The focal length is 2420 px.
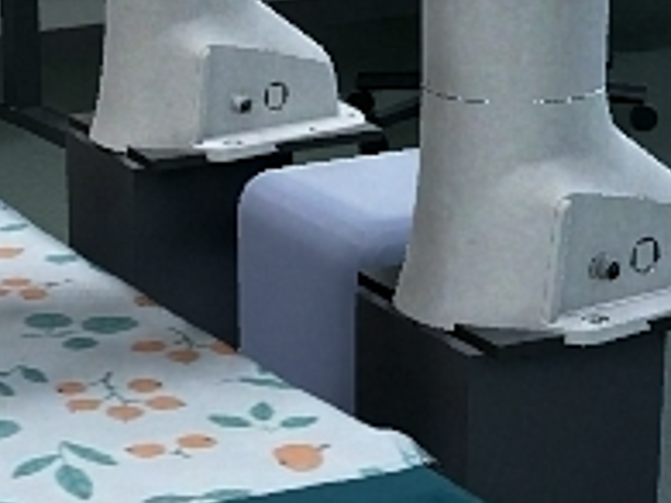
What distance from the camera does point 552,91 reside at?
146.0cm

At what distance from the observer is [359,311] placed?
157.9 centimetres

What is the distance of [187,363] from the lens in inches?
56.68

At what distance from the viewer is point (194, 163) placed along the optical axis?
1891mm

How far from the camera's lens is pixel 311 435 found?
132.3cm

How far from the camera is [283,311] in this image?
178.5 centimetres
